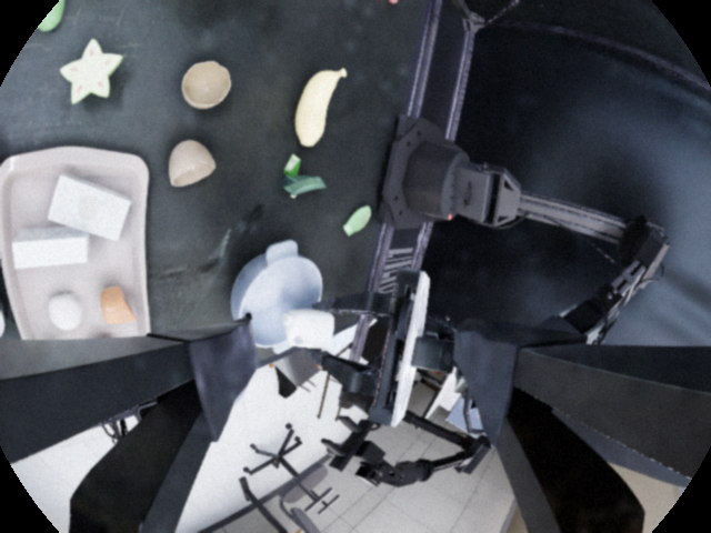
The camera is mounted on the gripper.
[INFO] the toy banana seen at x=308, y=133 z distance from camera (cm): 26.2
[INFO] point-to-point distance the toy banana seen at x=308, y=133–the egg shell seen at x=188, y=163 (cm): 13.0
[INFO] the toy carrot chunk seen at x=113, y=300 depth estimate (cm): 17.2
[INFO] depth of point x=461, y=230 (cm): 63.9
